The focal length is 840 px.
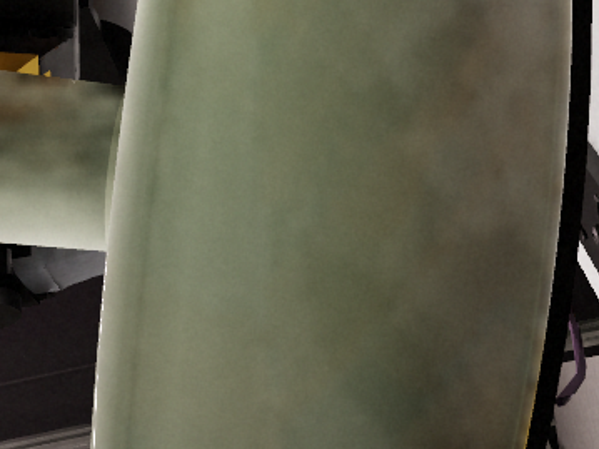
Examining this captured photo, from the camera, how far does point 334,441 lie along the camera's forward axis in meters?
0.049

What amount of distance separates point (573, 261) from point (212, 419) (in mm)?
24

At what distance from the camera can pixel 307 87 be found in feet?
0.152

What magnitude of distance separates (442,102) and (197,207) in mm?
15

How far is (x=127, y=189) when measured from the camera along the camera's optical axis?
0.048 metres

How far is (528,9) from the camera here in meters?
0.050

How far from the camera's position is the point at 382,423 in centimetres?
4.9

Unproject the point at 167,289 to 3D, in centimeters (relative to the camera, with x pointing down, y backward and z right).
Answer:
(0.4, -4.8, -0.7)

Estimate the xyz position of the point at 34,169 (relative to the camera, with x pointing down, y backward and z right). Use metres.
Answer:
(-0.006, -0.094, -0.030)

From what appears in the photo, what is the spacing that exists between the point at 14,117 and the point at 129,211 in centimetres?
5.3

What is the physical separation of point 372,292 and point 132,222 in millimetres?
14

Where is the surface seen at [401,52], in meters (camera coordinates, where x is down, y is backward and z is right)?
(-0.010, -0.047, 0.006)

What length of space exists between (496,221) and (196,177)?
0.017 m

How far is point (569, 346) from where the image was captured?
5.809 ft

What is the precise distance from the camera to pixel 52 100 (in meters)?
0.096

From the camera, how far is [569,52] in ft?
0.166

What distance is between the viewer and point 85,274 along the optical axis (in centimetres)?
51.3
